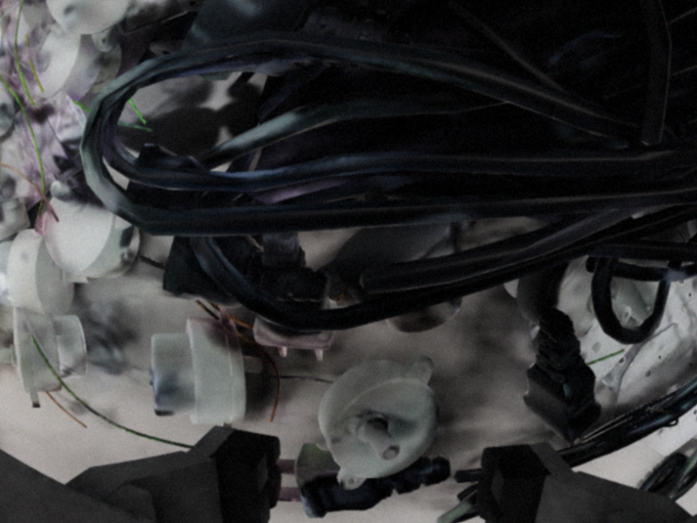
Subtracting the depth of pixel x=474, y=169 from that of pixel x=365, y=465 gives 0.041 m.
As the crow flies, pixel x=85, y=233 to the motor near x=387, y=404 is 0.104 m.
Seen from the camera, pixel x=502, y=290 lies at a depth of 0.127 m.
The motor near x=387, y=404 sits 0.099 m from the camera.
From the viewpoint of this photo, pixel x=427, y=390 is 0.103 m away.
Along the camera's viewing axis, pixel x=218, y=461 is 0.068 m out.
From the lens, pixel x=85, y=233 is about 0.110 m away.
